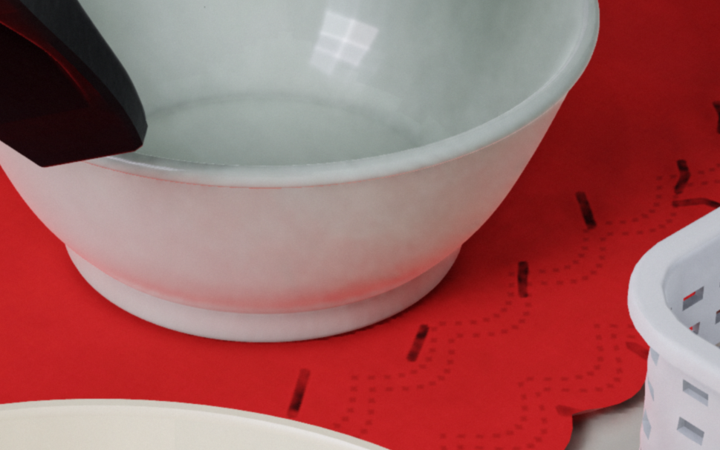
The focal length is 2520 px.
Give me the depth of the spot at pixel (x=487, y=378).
475 mm
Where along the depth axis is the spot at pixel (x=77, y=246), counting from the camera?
471 mm
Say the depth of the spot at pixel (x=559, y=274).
504 mm
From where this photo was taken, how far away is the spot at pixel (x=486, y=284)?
500 mm
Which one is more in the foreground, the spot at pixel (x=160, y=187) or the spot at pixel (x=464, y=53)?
the spot at pixel (x=160, y=187)
